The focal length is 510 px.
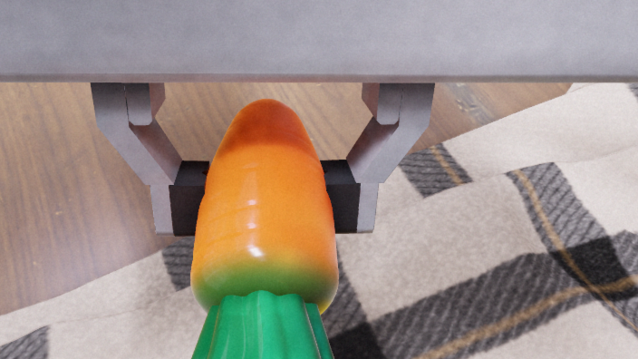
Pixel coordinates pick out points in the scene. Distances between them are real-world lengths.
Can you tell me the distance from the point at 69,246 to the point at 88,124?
93mm

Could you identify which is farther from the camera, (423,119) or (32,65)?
(423,119)

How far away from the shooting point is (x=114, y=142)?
0.410 feet

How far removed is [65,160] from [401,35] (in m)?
0.273

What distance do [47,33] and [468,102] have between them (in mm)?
324

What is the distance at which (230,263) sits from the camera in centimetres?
11.5

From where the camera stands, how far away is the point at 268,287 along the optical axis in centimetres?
11.5

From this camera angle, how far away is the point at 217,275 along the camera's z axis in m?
0.116

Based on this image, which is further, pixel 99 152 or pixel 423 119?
pixel 99 152

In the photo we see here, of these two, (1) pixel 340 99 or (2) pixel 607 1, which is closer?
(2) pixel 607 1

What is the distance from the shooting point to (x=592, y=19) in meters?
0.118

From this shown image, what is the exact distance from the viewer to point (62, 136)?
32.8cm

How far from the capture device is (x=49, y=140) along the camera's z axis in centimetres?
32.5

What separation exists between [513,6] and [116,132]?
0.096 metres

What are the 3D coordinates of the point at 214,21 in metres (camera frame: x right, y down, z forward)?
(-0.023, -0.034, 0.108)

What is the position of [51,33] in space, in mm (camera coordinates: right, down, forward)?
(-57, -31, 105)

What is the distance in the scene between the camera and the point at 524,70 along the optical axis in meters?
0.122
